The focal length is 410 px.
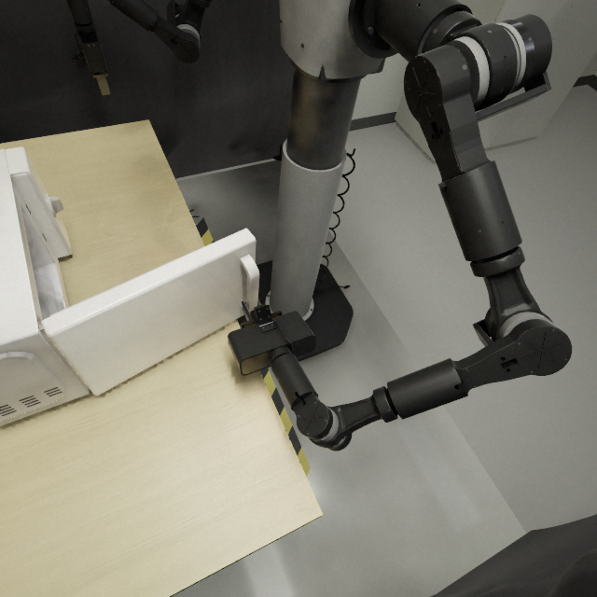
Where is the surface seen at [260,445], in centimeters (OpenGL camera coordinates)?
(-7.1, -27.6, -76.1)

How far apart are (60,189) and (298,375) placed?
0.85m

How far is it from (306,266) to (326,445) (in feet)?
2.80

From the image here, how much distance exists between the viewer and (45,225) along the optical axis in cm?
83.8

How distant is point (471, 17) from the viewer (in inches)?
22.76

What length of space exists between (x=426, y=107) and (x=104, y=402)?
0.75 m

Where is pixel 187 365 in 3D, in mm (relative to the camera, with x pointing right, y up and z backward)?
(-229, -137, -833)

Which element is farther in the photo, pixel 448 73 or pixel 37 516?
pixel 37 516

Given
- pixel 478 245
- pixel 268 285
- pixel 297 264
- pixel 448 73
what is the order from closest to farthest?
pixel 448 73 → pixel 478 245 → pixel 297 264 → pixel 268 285

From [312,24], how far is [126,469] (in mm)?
882

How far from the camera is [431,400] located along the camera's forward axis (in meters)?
0.59

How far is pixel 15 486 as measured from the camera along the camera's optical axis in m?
0.68

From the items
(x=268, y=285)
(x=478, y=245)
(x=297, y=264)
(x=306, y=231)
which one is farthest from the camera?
(x=268, y=285)

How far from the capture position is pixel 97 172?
3.654 ft

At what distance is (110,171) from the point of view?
1.12 m

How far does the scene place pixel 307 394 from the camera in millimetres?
645

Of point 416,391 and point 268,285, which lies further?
point 268,285

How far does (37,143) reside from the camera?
3.779ft

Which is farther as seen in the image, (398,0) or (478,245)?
(398,0)

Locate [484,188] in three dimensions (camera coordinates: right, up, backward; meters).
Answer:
(0.258, 0.152, -0.563)

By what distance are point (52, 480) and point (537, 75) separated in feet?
3.28

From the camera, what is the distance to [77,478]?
2.289 feet

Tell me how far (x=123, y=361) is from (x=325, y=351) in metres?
1.06
